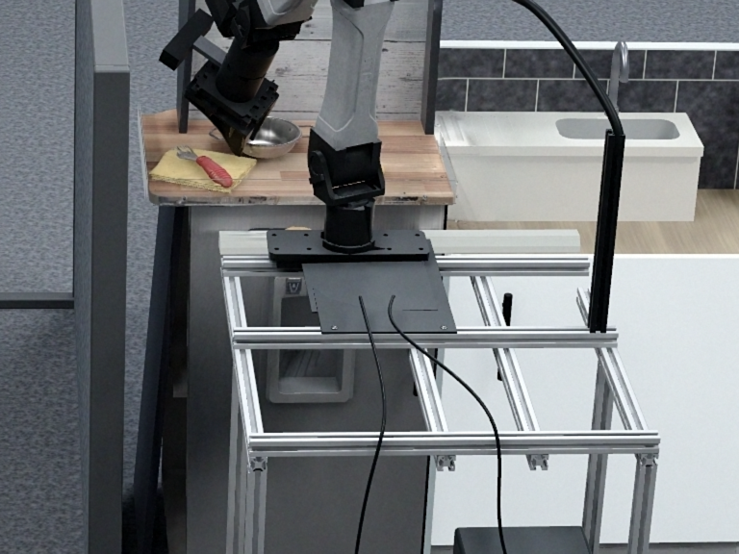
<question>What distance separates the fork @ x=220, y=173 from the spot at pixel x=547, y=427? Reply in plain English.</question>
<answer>The distance of the fork @ x=220, y=173 from the spot at pixel x=547, y=427 is about 0.62 m.</answer>
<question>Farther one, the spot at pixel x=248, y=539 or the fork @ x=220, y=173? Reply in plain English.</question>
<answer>Ranking the spot at pixel x=248, y=539 and the fork @ x=220, y=173 by depth, the farther comes out as the fork @ x=220, y=173.</answer>
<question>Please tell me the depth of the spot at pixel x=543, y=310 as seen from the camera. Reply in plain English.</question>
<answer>From where the picture was taken, the spot at pixel x=543, y=310 is about 4.01 m away.</answer>
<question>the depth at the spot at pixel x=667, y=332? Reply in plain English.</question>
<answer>The z-distance from the camera to the spot at pixel x=667, y=332 is 4.05 m.</answer>
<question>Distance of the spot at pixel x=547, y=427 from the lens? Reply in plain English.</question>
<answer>The camera's distance to the spot at pixel x=547, y=427 comes out to 4.10 m.</answer>
